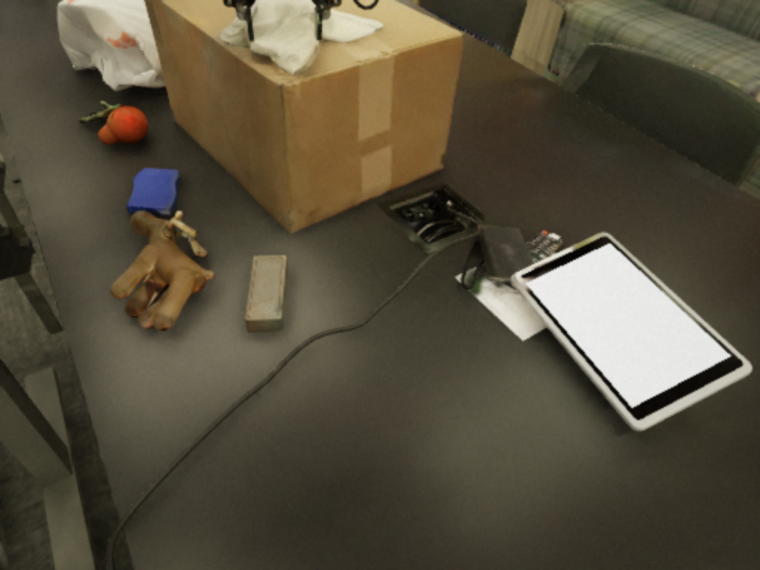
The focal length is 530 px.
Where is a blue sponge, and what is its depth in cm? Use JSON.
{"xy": [147, 187], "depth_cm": 93.7}
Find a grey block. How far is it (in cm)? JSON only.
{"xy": [275, 287], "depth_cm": 77.4}
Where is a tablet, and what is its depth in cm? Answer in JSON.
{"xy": [594, 294], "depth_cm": 74.8}
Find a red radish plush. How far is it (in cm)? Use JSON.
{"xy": [120, 129], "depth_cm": 101.7}
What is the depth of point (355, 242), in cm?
89.6
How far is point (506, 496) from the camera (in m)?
0.606
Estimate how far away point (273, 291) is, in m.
0.767
